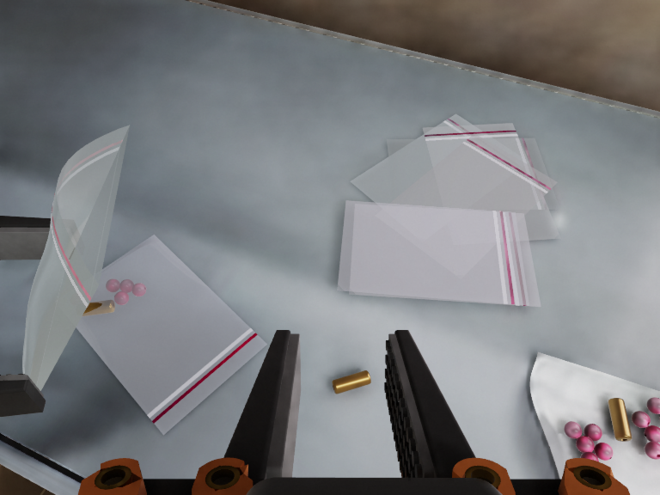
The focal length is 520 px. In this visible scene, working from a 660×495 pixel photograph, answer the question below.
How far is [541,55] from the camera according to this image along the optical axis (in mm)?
595

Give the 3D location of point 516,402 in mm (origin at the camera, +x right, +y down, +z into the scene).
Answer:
(95, 79, 262)

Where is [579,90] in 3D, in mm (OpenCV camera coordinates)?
(295, -185, 609)

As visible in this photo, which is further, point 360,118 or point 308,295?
point 360,118

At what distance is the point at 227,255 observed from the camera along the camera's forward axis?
0.317 metres

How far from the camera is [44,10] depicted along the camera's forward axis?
1.581 feet

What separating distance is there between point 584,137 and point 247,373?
0.293m

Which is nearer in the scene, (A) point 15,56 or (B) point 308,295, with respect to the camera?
(B) point 308,295

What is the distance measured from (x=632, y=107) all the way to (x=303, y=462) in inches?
14.03

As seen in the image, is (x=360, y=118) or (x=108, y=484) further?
(x=360, y=118)

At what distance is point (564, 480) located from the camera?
89 mm

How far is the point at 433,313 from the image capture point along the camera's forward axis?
29.3cm

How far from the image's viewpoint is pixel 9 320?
0.291m

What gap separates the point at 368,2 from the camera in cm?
63.3

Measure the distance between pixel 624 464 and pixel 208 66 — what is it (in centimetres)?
39.6

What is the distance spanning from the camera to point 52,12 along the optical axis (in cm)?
48.0

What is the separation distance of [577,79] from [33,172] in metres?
0.568

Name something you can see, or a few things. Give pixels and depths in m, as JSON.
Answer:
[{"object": "gold tube", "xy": [347, 383], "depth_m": 0.261}, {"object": "empty zip bag", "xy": [375, 257], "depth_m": 0.307}, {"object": "filled zip bag", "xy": [149, 286], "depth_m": 0.294}, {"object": "clear zip bag", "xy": [51, 326], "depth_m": 0.177}]
